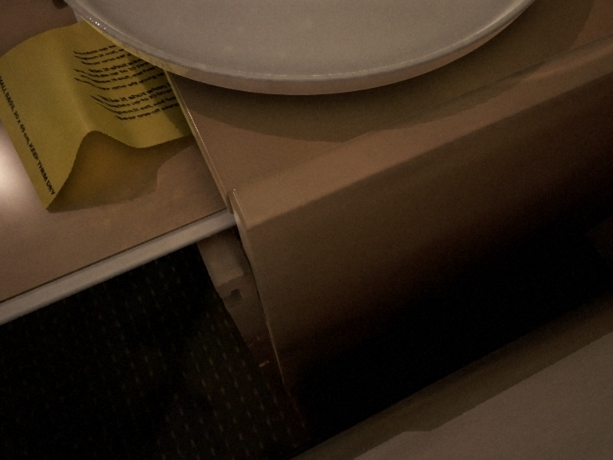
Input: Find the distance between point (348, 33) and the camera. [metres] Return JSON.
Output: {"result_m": 0.214}
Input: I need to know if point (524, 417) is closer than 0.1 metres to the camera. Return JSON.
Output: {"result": false}
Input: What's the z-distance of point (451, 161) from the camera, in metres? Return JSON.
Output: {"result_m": 0.218}
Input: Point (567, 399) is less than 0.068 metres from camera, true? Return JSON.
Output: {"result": false}
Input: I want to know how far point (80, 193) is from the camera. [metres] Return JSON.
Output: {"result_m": 0.230}
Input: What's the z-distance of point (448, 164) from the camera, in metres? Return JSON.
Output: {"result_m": 0.220}
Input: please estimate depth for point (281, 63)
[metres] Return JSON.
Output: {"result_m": 0.207}
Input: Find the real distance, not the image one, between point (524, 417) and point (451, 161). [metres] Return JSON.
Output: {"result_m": 0.106}
